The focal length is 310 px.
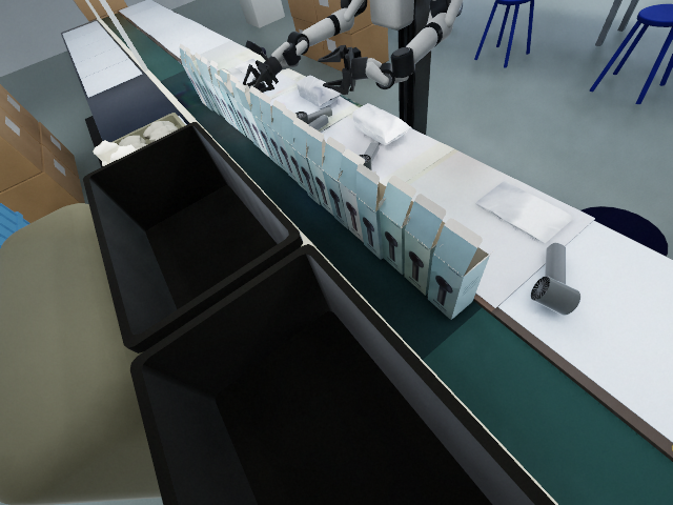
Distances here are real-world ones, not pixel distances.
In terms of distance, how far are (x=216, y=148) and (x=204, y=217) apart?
269 mm

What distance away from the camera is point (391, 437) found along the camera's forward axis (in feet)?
1.74

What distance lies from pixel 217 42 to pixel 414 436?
2.44 meters

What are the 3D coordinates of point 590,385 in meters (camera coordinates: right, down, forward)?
(0.445, 0.233, 0.537)

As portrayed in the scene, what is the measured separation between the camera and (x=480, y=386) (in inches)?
22.65

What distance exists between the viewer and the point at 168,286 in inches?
32.36

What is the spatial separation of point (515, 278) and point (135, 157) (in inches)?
39.86

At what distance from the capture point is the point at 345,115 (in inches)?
47.25

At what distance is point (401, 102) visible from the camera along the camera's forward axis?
1.54 m

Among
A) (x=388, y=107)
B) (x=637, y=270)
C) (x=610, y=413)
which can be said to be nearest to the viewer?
(x=610, y=413)

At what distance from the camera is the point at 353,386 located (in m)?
0.59

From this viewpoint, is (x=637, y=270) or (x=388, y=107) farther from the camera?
(x=388, y=107)

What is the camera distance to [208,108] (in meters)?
1.48

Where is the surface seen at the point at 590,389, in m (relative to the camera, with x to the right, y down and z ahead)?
(0.442, 0.239, 0.534)

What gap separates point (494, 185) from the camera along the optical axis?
0.85 m

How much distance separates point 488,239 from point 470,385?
35.0 centimetres

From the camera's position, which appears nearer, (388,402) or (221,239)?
(388,402)
